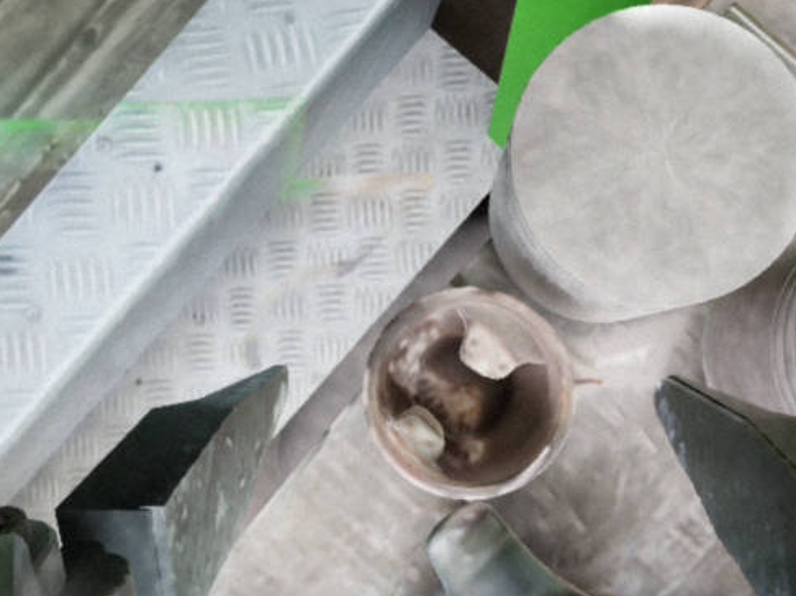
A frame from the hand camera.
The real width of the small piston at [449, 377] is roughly 2.2 in.
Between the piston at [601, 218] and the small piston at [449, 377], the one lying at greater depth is the small piston.
